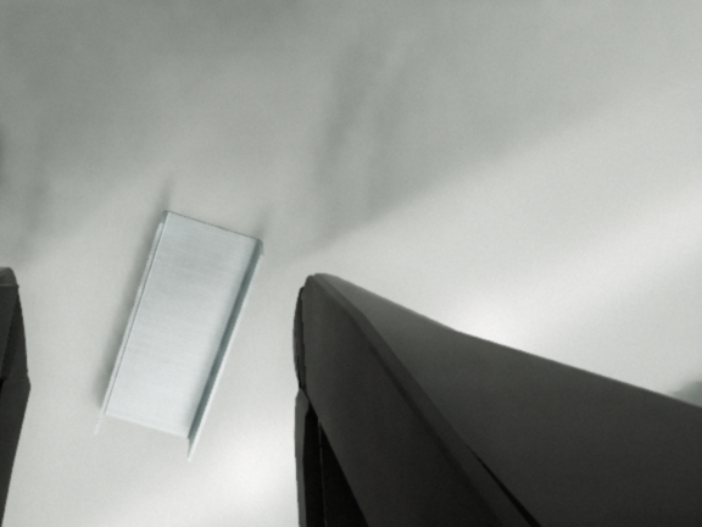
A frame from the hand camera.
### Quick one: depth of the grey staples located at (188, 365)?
11.7 cm.

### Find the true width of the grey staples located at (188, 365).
1.3 cm.

